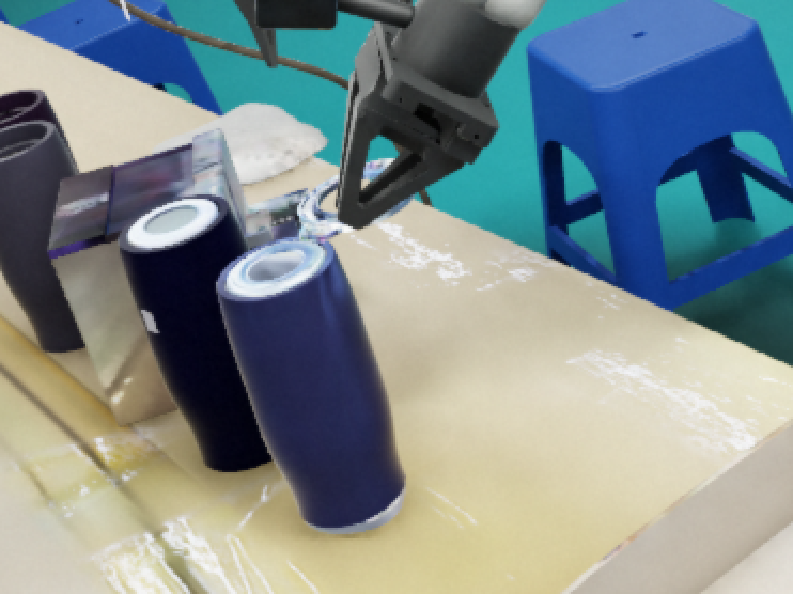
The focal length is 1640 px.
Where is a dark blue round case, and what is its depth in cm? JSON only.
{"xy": [317, 396], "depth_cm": 94.5}
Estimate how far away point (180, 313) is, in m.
1.03
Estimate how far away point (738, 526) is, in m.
0.87
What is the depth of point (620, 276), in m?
2.31
